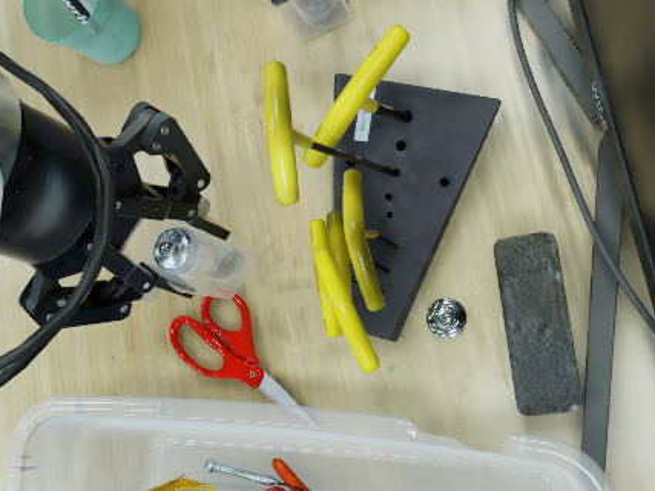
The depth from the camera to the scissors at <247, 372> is 0.63m.
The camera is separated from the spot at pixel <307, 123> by 0.65m.
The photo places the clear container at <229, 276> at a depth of 0.52m.
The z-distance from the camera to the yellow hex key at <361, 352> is 0.45m.
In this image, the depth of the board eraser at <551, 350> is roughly 0.54m.
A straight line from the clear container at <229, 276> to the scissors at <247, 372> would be 0.14m long.
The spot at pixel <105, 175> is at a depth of 0.34m.
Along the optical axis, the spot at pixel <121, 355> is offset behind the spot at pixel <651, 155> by 0.23m.
